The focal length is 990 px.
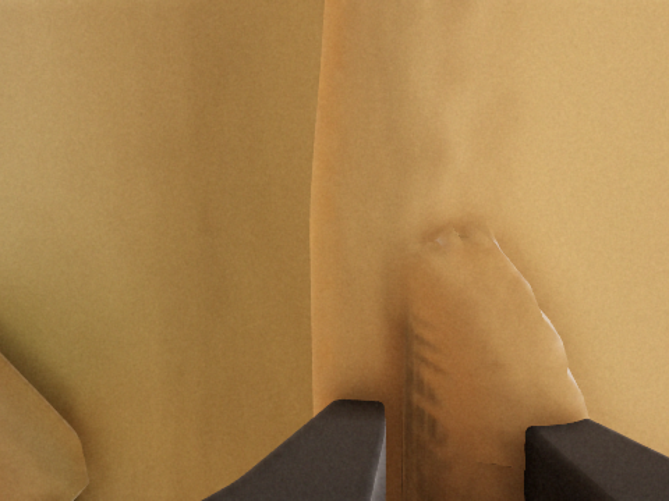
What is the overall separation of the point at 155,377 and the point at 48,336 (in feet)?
0.064

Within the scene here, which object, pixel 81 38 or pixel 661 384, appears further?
pixel 81 38

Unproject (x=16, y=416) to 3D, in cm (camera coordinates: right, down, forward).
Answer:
(-4.3, 2.3, 13.7)

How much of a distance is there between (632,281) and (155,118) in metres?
0.083

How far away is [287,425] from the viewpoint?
0.571 ft

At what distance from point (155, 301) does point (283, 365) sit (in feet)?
0.092

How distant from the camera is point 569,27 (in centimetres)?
7.0

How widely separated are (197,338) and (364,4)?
101 mm

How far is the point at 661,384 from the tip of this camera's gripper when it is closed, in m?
0.022

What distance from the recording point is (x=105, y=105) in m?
0.139

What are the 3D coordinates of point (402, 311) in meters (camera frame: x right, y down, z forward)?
(0.005, 0.004, 0.070)

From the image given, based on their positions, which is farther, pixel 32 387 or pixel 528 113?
pixel 32 387

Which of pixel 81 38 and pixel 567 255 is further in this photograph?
pixel 81 38

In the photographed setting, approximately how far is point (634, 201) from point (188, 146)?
8.3 cm

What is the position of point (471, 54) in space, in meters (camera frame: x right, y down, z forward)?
(0.009, -0.013, 0.067)

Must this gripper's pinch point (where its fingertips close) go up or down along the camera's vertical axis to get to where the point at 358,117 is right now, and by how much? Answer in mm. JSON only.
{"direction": "up", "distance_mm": 27}

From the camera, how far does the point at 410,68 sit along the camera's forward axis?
0.065 m

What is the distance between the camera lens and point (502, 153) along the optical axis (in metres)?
0.071

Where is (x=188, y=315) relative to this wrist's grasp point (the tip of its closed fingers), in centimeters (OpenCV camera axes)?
(-3.2, -0.7, 7.1)

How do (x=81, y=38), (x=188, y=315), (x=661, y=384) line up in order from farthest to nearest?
(x=188, y=315)
(x=81, y=38)
(x=661, y=384)

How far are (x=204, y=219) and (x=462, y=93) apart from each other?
9.1 cm

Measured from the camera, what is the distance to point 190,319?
157mm

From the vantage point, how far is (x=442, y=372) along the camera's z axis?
6.7 centimetres

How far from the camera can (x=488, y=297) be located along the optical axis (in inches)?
2.60

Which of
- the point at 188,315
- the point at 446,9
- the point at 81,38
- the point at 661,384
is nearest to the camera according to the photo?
the point at 446,9

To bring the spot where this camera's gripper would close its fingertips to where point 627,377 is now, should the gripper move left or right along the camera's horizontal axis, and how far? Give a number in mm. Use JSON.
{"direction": "right", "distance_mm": 17}

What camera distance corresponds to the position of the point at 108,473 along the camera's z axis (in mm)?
157
